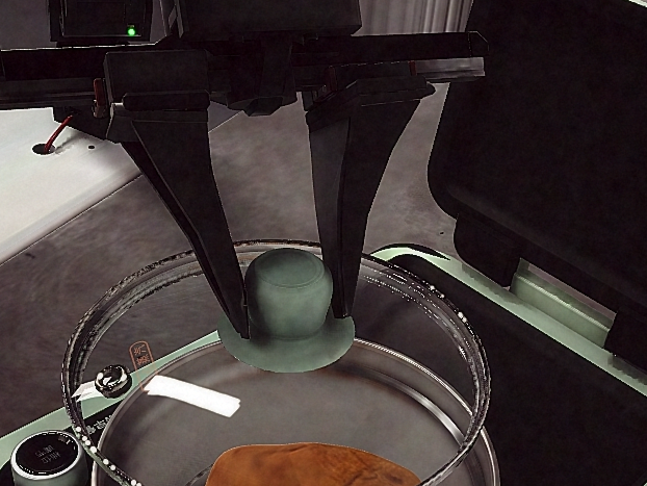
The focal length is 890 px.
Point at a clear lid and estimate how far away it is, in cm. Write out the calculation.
Location: (263, 407)
Endpoints: (62, 386), (490, 386)
Apparent size = 490 - 62 = 428 px
Physical size ≈ 15.2 cm
Depth = focal length × physical size / apparent size = 890 × 15.2 / 428 = 31.6 cm
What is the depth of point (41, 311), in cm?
61.5
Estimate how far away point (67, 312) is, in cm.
61.8
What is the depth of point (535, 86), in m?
0.56
